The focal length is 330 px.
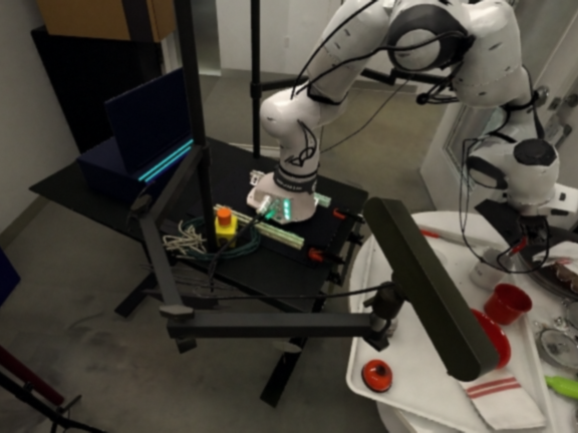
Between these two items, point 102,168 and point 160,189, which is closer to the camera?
point 102,168

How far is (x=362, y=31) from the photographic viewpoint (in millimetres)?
582

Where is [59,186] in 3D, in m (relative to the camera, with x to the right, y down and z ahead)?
(-0.795, -0.102, 1.110)

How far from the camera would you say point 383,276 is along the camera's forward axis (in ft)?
3.310

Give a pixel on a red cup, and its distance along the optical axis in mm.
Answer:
[501,309], 886 mm

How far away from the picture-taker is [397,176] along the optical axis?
2.707 metres

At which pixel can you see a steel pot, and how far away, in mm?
(539, 346), 859 mm

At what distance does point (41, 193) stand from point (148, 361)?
85.3 cm

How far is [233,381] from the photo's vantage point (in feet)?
4.714

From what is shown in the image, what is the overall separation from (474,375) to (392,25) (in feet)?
1.692

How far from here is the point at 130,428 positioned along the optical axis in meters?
1.275

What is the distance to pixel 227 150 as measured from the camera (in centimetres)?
135.5

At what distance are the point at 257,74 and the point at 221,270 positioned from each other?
0.668m

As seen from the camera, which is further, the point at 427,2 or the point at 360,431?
the point at 360,431

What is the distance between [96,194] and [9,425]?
100.3cm

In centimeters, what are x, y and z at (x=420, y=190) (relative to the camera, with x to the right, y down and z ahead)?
(102.7, -20.0, 258.8)

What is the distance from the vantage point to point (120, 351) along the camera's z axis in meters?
1.490

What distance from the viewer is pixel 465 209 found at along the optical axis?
2043 mm

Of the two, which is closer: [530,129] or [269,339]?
[530,129]
